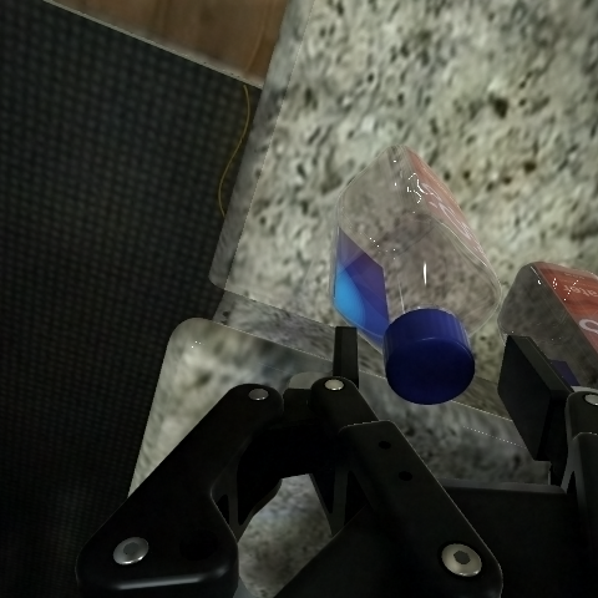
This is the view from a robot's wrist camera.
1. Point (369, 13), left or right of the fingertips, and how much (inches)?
The left-right offset of point (369, 13) with respect to the end effector is 0.7 in to the left.
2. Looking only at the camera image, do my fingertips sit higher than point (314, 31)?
No.
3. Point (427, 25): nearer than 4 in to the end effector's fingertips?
No
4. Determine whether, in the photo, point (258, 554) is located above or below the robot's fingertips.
Point (258, 554) appears below the robot's fingertips in the photo.
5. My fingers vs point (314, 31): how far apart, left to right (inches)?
Lining my fingers up with point (314, 31) takes a sideways move of 1.9 in to the left.
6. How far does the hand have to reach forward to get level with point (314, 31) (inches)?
The approach-axis offset between the TCP and point (314, 31) is 5.8 in.
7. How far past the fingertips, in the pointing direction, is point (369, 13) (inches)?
Looking down the gripper's axis, the fingertips are behind point (369, 13) by 5.8 in.
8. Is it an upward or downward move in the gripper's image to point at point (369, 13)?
Going by the hand-eye camera, the hand must shift toward point (369, 13) up.
